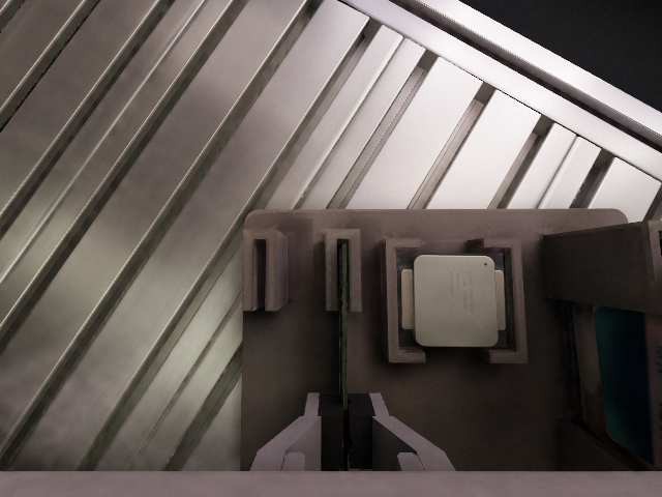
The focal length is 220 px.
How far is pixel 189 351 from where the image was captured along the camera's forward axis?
0.406ft

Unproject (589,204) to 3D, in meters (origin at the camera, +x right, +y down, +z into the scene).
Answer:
(0.151, -0.026, 0.130)

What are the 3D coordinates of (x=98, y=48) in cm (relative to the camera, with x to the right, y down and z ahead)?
(-14.3, -12.3, 13.7)

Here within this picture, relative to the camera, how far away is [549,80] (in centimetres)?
13.7

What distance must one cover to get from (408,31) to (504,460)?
245mm

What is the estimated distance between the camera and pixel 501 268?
0.355 ft

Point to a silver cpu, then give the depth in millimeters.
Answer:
(474,309), 103 millimeters

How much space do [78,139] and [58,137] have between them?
0.042 feet

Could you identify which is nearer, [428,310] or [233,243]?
[428,310]

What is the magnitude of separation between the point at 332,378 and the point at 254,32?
0.208 metres

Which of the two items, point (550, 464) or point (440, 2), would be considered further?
point (440, 2)

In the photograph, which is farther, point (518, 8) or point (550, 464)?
point (518, 8)

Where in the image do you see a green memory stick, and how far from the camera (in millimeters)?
[344, 388], 85 millimeters

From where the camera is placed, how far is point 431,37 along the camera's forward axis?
0.448 feet

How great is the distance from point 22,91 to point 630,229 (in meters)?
0.324

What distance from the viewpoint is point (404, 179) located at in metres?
0.131

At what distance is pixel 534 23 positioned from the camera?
1.038 meters

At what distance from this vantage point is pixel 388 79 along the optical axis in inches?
5.33

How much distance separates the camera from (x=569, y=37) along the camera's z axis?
1032 mm
